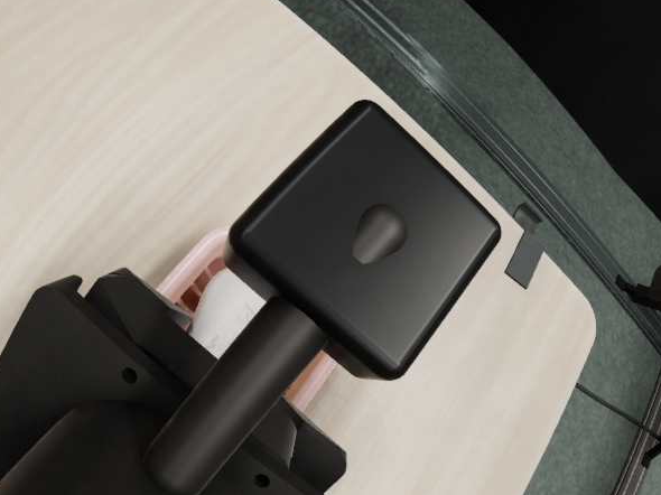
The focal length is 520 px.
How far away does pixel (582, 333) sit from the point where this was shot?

0.34 m

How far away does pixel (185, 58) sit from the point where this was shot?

0.29 m

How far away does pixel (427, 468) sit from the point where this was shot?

0.27 m

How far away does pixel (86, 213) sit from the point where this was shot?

0.24 m

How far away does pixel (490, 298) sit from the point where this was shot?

0.31 m

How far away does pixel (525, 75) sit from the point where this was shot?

1.36 m

